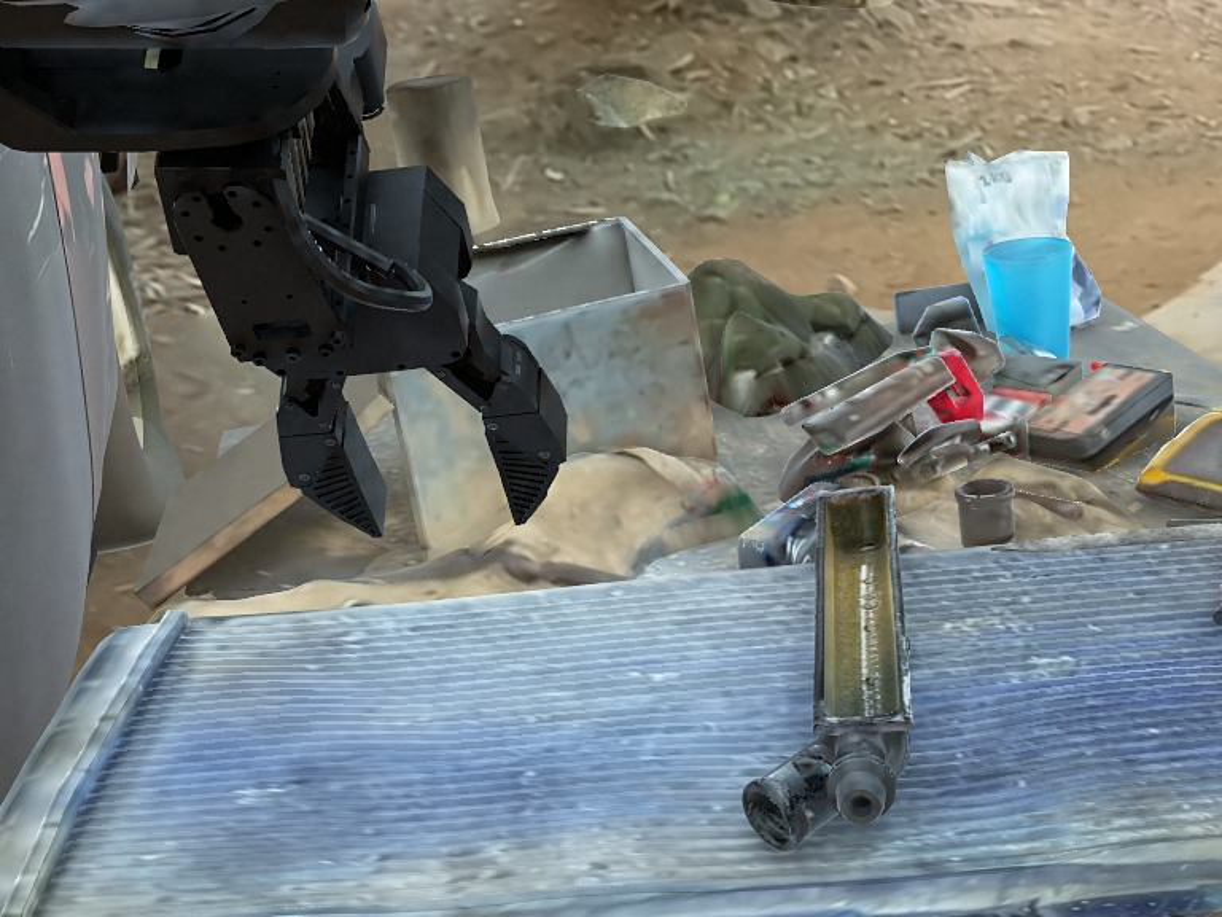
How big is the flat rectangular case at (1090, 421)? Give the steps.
True size: about 11.0 cm
Edges: (1028, 451), (1173, 383)
Size in pixels = sqrt((1173 - 1028)^2 + (451 - 383)^2) = 160 px
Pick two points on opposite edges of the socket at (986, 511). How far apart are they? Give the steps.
True size: about 3.3 cm
Edges: (957, 514), (1013, 509)
Size in pixels = sqrt((1013 - 957)^2 + (514 - 509)^2) = 56 px
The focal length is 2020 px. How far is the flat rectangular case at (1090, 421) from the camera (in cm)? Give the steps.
Distance from the camera = focal length * true size / size in pixels = 2020 * 11.0 / 160 = 138.9 cm
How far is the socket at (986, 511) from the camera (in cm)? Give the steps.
Distance from the camera = focal length * true size / size in pixels = 2020 * 3.3 / 56 = 119.0 cm
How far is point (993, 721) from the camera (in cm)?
93.3
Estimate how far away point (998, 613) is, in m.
1.032
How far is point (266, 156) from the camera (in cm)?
64.0
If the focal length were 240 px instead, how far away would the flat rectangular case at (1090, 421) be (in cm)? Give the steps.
Distance from the camera = focal length * true size / size in pixels = 240 * 11.0 / 160 = 16.5 cm
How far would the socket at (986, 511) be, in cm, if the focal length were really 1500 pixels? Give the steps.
Distance from the camera = focal length * true size / size in pixels = 1500 * 3.3 / 56 = 88.4 cm
